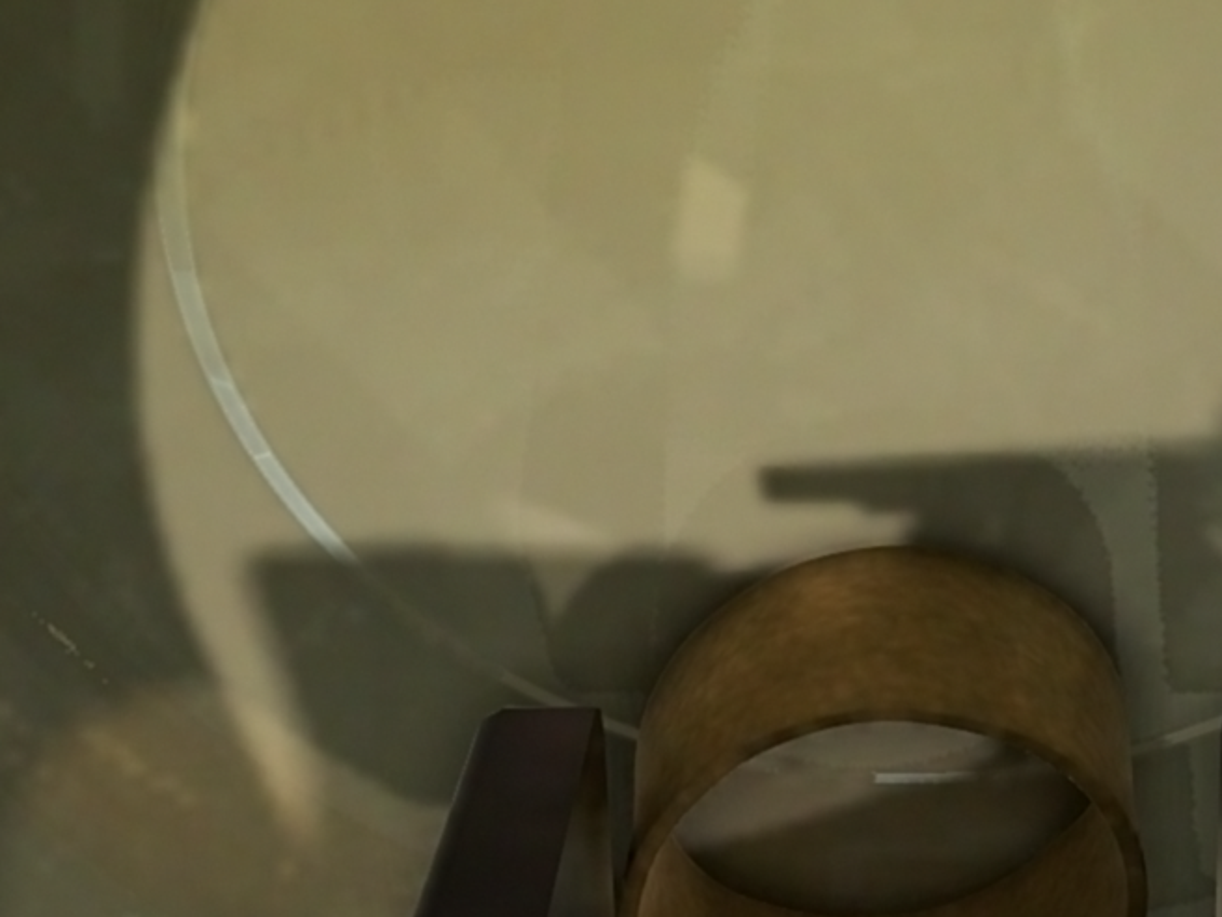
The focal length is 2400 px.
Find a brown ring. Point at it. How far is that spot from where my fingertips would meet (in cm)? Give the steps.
Where the fingertips would meet: at (915, 858), depth ≈ 13.1 cm
Brown ring: at (1004, 660), depth ≈ 12.4 cm
Ahead = object depth − fingertip depth = 12.4 − 13.1 = -0.7 cm
Right of the fingertips ≈ 0.5 cm
Down from the fingertips ≈ -1.2 cm
Distance = √(ahead² + right² + down²) = √((-0.7)² + 0.5² + (-1.2)²) = 1.5 cm
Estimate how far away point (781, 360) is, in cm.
12.1
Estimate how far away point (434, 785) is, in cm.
14.1
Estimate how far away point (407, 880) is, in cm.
14.3
